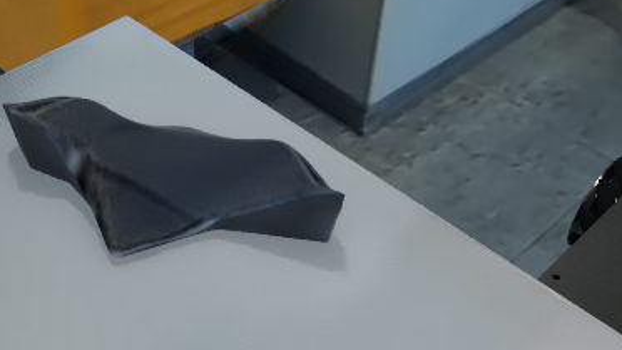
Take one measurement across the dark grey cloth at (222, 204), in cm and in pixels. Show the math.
Real size ≈ 16.9 cm
Edges: (26, 162), (334, 228)
Size in the image = sqrt((334 - 26)^2 + (228 - 162)^2) = 315 px
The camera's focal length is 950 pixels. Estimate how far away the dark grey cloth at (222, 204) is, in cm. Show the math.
Distance = focal length * real size / size in the image = 950 * 16.9 / 315 = 51.0 cm
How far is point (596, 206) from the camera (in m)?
1.571
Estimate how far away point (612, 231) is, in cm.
124.5
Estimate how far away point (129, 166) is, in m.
0.485
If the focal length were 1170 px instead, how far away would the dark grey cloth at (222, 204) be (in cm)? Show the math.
Distance = focal length * real size / size in the image = 1170 * 16.9 / 315 = 62.8 cm
